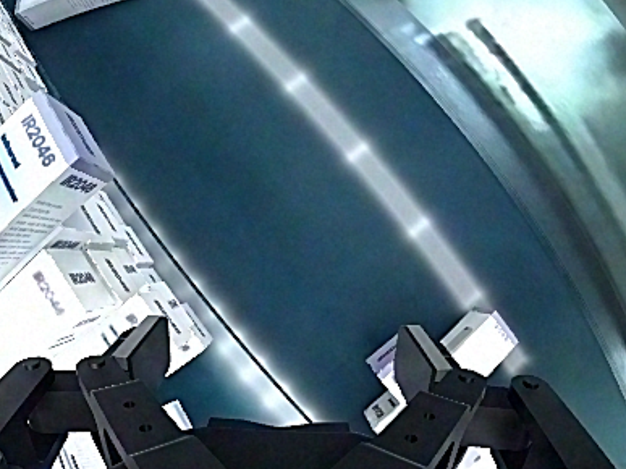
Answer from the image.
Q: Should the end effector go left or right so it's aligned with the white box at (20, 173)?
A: Left, I think.
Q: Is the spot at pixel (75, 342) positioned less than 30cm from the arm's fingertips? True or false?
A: True.
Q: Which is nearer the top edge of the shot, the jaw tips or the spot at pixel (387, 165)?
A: The spot at pixel (387, 165) is nearer the top of the shot than the jaw tips.
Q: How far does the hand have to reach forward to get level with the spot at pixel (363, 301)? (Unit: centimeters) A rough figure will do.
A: About 25cm, forward only.
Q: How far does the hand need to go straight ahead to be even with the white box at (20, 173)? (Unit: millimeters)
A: 25mm in the pointing direction.
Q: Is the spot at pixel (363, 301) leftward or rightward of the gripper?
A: Confirmed: right.
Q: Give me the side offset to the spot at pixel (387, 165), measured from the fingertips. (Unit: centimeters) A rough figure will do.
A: That's 11cm right.
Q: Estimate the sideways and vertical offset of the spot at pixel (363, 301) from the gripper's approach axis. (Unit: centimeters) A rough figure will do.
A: It's 8cm right and 7cm down.
